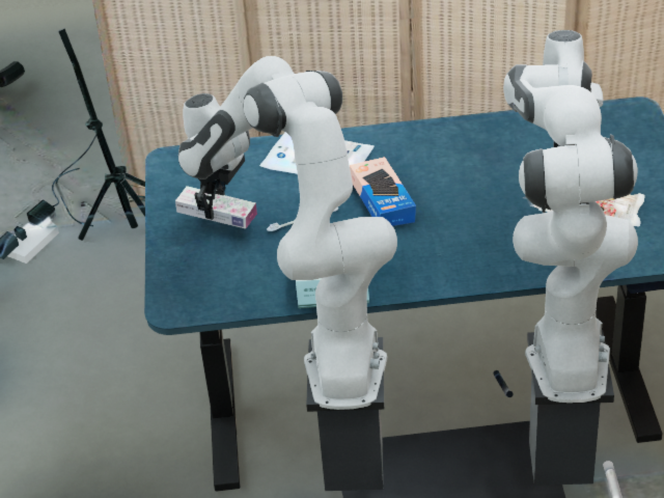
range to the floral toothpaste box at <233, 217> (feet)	11.9
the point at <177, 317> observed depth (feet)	11.4
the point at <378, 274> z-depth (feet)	11.6
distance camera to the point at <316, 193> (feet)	9.9
